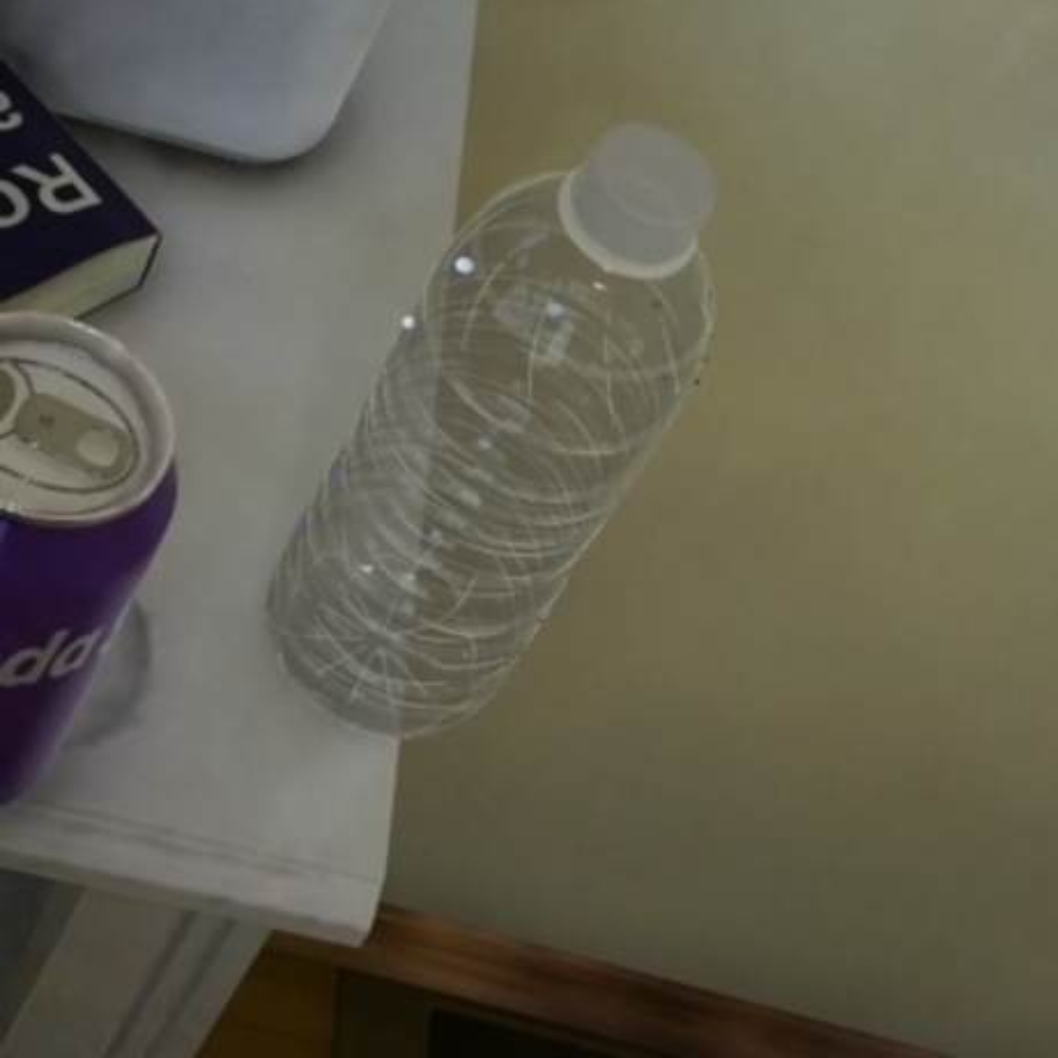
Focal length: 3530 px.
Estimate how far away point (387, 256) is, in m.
0.969
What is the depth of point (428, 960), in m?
1.606
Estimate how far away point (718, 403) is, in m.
1.327
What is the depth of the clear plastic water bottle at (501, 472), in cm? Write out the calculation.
Physical size ≈ 6.1 cm
Edges: (372, 390), (597, 533)
Size in the image = √((597 − 372)² + (533 − 390)²) = 267 px
Distance = focal length × physical size / size in the image = 3530 × 6.1 / 267 = 80.6 cm
